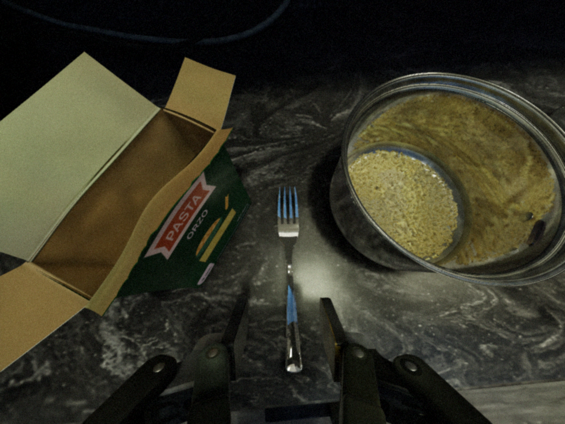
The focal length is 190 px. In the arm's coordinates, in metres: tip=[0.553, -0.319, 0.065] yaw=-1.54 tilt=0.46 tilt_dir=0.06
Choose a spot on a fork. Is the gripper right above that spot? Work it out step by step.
Fork: pixel (292, 353)
Where the gripper would land: (284, 295)
Error right in the picture ~ 0.007 m
Error up in the picture ~ -0.052 m
Picture right, in the arm's axes = (cos(yaw), sin(yaw)) = (cos(-1.54), sin(-1.54)) = (0.031, -1.000)
Picture up, in the arm's axes = (-sin(yaw), cos(yaw)) = (1.000, 0.031)
Move = error right * picture right + error up * picture up = 0.007 * (0.031, -1.000) + (-0.052) * (1.000, 0.031) = (-0.052, -0.009) m
New position = tip + move = (0.553, -0.319) + (-0.052, -0.009) = (0.501, -0.328) m
Distance to move = sqrt((-0.052)**2 + (-0.009)**2) = 0.053 m
Lined up (within 0.02 m)? 0.053 >= 0.02, so no
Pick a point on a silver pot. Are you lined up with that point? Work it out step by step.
Silver pot: pixel (451, 129)
Where the gripper would land: (284, 295)
Error right in the picture ~ 0.177 m
Error up in the picture ~ 0.168 m
Picture right, in the arm's axes = (cos(yaw), sin(yaw)) = (cos(-1.54), sin(-1.54)) = (0.031, -1.000)
Picture up, in the arm's axes = (-sin(yaw), cos(yaw)) = (1.000, 0.031)
Move = error right * picture right + error up * picture up = 0.177 * (0.031, -1.000) + 0.168 * (1.000, 0.031) = (0.173, -0.172) m
New position = tip + move = (0.553, -0.319) + (0.173, -0.172) = (0.726, -0.491) m
Distance to move = sqrt(0.173**2 + (-0.172)**2) = 0.244 m
Lined up (within 0.02 m)? 0.244 >= 0.02, so no
